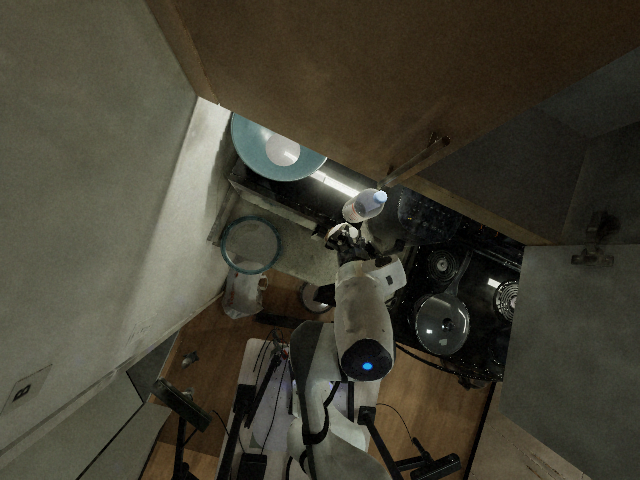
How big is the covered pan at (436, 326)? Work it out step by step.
True span ~ 27.3 cm
Opposite edges: (442, 292), (442, 355)
Span in pixels = 355 - 292 = 63 px
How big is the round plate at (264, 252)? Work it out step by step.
True span ~ 25.5 cm
Opposite edges: (230, 266), (271, 224)
Span in pixels = sqrt((271 - 230)**2 + (266 - 224)**2) = 59 px
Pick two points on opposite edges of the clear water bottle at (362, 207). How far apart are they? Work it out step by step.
True span ~ 7.2 cm
Opposite edges: (356, 196), (368, 218)
Span in pixels = sqrt((368 - 356)**2 + (218 - 196)**2) = 25 px
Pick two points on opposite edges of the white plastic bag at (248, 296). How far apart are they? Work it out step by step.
True span ~ 27.3 cm
Opposite edges: (226, 291), (262, 299)
Span in pixels = sqrt((262 - 226)**2 + (299 - 291)**2) = 37 px
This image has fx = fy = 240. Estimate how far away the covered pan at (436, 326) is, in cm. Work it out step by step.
Depth = focal length * true span / span in pixels = 240 * 27.3 / 63 = 104.0 cm
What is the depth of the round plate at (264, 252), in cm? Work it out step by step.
Depth = focal length * true span / span in pixels = 240 * 25.5 / 59 = 103.7 cm
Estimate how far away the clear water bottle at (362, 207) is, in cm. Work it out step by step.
Depth = focal length * true span / span in pixels = 240 * 7.2 / 25 = 69.1 cm
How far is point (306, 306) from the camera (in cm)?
193.2
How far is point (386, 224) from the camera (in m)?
0.960
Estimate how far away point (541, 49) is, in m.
0.190
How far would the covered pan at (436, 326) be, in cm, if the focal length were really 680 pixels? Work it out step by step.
Depth = focal length * true span / span in pixels = 680 * 27.3 / 63 = 294.7 cm
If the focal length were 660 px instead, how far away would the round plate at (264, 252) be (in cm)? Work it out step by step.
Depth = focal length * true span / span in pixels = 660 * 25.5 / 59 = 285.3 cm
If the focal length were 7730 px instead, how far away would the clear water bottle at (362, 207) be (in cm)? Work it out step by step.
Depth = focal length * true span / span in pixels = 7730 * 7.2 / 25 = 2226.2 cm
